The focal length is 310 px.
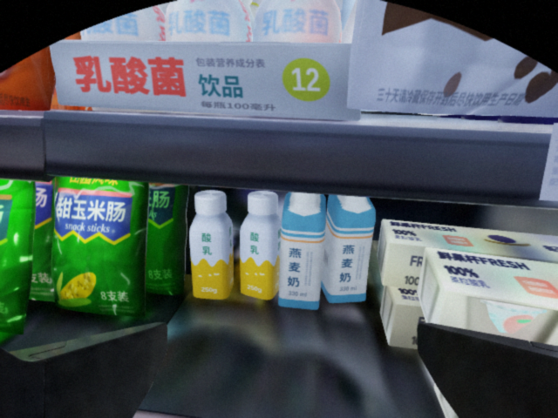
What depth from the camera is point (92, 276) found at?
1.102ft

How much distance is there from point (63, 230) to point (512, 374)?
0.394m

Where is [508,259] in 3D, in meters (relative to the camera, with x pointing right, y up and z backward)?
(0.213, -0.047, -0.288)

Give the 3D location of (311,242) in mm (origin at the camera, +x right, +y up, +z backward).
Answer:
(37, -37, -346)

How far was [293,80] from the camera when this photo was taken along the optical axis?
0.592ft

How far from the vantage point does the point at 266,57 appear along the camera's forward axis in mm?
178

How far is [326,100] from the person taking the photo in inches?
7.15

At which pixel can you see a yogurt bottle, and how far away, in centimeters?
(214, 242), 36.0 centimeters

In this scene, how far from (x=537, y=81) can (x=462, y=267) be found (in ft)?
0.581

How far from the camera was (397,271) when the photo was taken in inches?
12.83

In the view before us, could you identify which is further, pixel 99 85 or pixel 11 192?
pixel 11 192

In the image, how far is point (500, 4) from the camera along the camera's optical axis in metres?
0.014

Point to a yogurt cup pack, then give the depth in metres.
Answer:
(407, 239), 0.326 metres

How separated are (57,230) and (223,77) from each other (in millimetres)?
281

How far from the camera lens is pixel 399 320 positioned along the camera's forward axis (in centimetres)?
30.9

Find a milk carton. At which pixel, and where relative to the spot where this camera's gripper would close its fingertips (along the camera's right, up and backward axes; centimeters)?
(297, 226), offset (1.6, 2.6, -23.5)

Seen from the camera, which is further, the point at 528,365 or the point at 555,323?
the point at 555,323

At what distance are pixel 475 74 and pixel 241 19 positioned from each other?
135 millimetres

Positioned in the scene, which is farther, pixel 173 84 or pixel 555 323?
pixel 555 323

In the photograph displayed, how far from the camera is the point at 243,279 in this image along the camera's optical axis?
38.9 centimetres

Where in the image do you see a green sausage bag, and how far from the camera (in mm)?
(85,227), 332 mm
